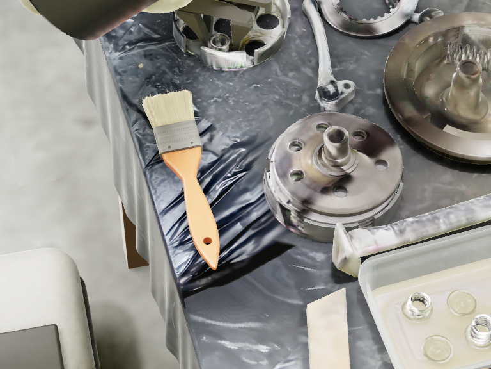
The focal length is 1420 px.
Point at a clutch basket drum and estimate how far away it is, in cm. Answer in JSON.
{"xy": [318, 168], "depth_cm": 119.2}
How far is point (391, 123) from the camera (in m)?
1.266
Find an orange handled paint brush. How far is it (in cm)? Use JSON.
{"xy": [182, 128], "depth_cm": 124.4}
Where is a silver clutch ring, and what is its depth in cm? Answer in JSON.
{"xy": [330, 13], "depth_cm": 133.4}
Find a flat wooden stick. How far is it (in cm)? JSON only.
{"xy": [321, 346], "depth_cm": 112.0}
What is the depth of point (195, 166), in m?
1.221
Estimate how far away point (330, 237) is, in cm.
118.0
